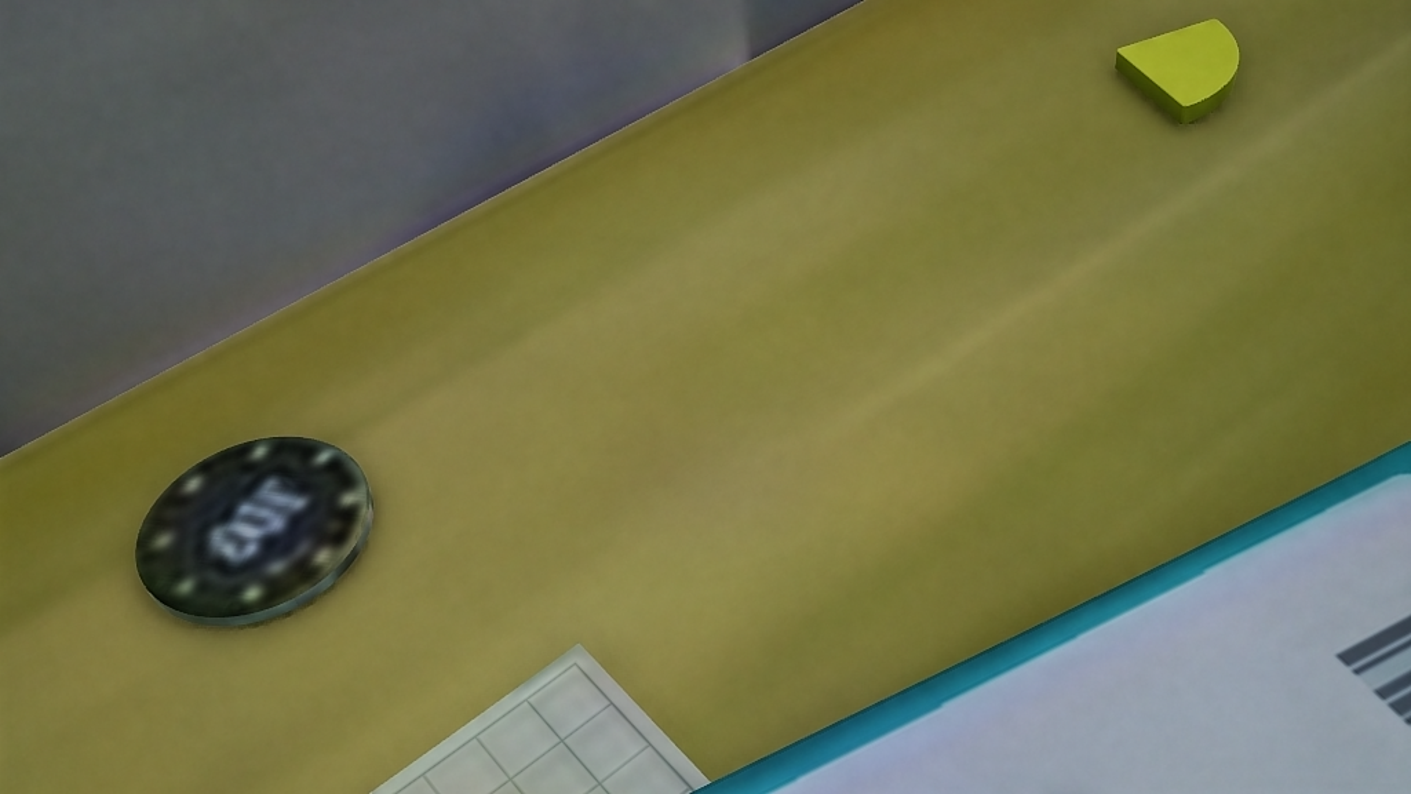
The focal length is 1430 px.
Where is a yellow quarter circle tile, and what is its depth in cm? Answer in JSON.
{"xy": [1185, 55], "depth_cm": 31.2}
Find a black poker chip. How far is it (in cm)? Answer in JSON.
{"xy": [261, 496], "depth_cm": 24.8}
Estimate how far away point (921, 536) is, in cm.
23.2
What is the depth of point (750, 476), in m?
0.245
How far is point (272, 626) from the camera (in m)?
0.232
